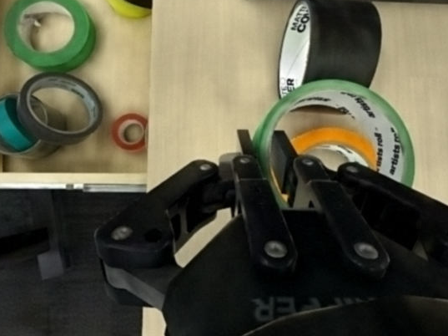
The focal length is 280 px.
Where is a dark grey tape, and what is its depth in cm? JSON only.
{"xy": [85, 91], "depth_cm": 38.8}
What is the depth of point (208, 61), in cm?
26.9
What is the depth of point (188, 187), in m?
0.107
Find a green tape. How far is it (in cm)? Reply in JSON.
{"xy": [358, 102], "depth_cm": 16.7}
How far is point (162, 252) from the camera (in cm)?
8.1
